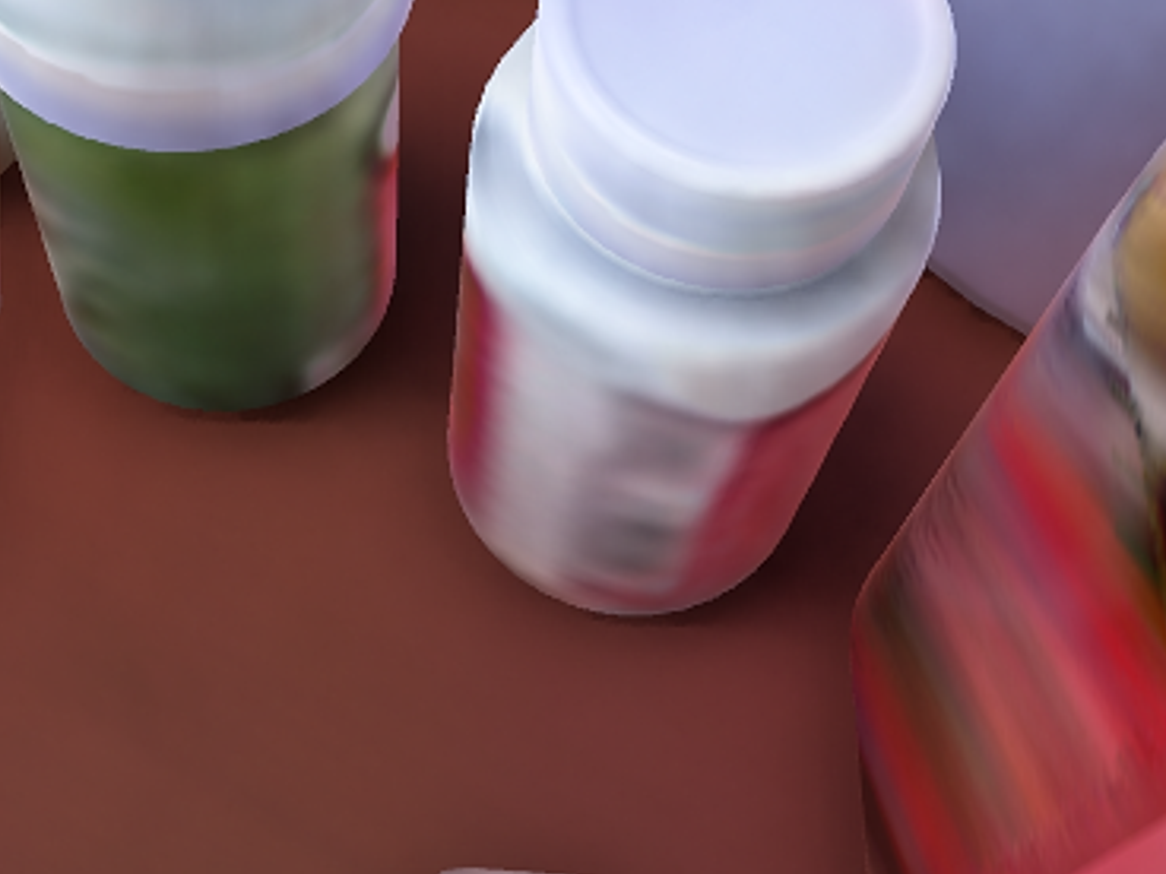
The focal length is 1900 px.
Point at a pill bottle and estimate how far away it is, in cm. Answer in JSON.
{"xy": [685, 194], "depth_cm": 15.9}
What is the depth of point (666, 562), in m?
0.221
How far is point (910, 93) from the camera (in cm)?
16.3
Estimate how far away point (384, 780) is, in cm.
22.8
